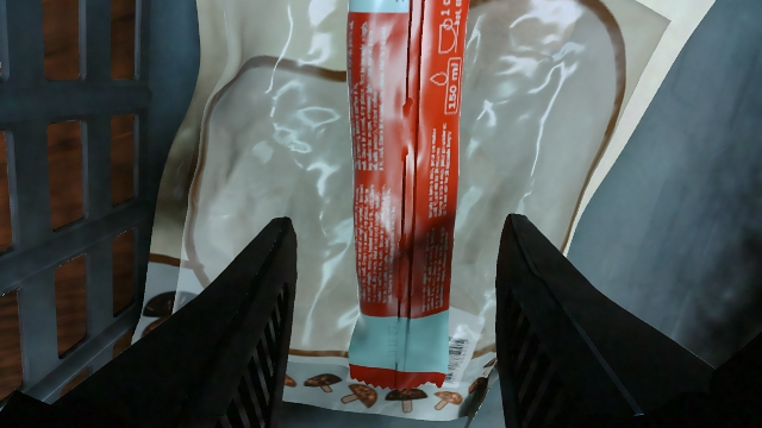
depth reading for pixel x=147, y=64: 140mm
pixel x=79, y=138 forward distance from tips along the tool axis: 83mm
pixel x=79, y=138 side relative to gripper (left/right): left
fingertips to pixel x=74, y=57: 154mm
pixel x=147, y=64 sideways correction: left 72mm
